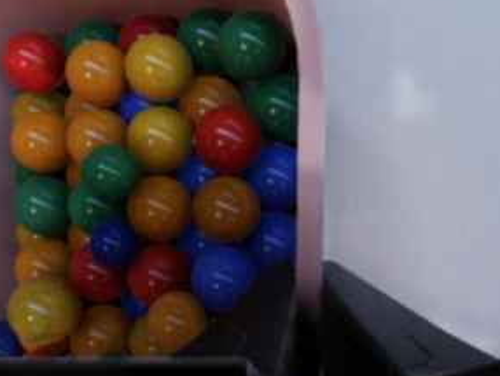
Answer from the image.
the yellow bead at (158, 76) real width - 17 millimeters
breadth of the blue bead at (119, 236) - 12 millimeters
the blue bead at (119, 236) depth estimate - 126 millimeters
